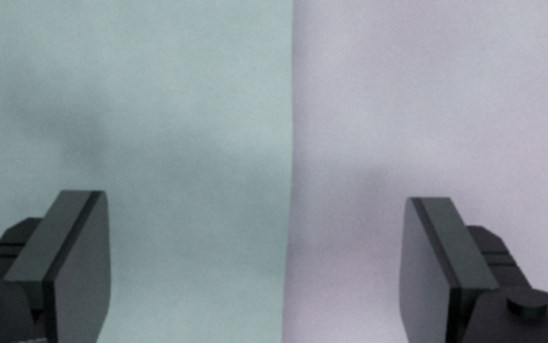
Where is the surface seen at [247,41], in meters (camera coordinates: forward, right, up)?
(0.159, -0.005, 0.022)

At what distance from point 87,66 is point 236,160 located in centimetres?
3.1

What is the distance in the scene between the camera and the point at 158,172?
0.559 feet

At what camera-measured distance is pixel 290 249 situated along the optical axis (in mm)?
178

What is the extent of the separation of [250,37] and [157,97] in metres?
0.02

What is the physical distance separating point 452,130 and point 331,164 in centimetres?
2.3

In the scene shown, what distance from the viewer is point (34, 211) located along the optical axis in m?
0.17

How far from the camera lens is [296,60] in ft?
0.55

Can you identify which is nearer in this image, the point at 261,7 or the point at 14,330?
the point at 14,330

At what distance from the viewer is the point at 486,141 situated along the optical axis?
0.17 m

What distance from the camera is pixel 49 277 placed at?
0.12 m

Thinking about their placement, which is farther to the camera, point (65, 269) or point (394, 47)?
point (394, 47)

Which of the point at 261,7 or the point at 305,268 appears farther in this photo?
the point at 305,268

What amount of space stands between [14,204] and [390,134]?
71mm

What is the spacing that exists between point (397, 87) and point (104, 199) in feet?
0.18

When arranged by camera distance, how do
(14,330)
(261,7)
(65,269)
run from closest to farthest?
1. (14,330)
2. (65,269)
3. (261,7)

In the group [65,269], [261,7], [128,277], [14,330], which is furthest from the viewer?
[128,277]

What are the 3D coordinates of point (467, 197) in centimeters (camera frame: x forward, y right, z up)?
(17.5, 3.7, -0.5)

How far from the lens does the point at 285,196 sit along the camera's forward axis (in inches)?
6.67

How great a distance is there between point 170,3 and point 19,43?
0.03m

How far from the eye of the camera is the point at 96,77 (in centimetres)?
16.5

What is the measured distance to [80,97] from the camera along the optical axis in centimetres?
16.7

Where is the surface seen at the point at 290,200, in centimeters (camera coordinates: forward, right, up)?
(17.5, 0.3, -0.6)
